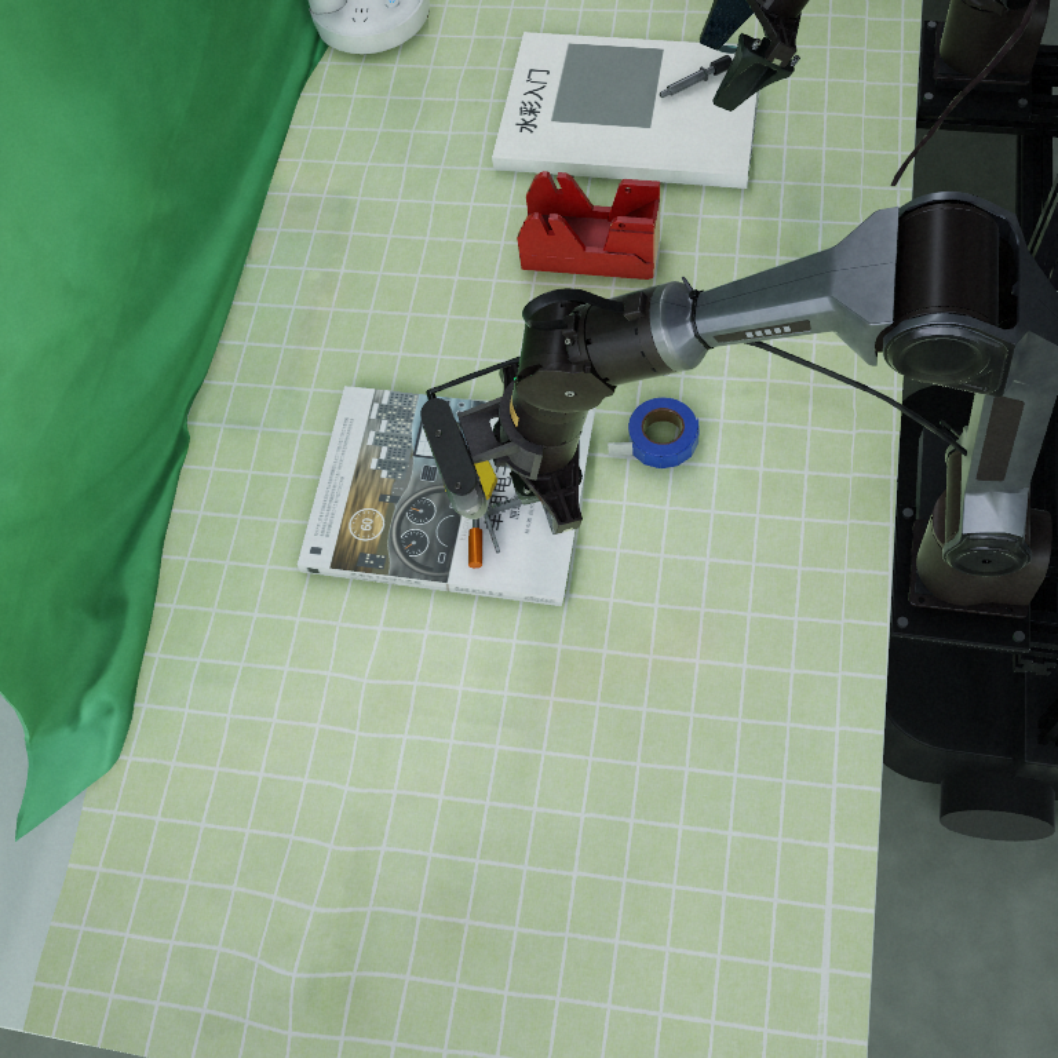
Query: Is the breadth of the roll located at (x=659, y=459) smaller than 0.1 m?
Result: yep
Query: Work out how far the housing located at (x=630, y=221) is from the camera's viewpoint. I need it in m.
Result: I'd estimate 1.185 m.
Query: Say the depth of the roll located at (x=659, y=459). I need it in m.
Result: Its depth is about 1.142 m.
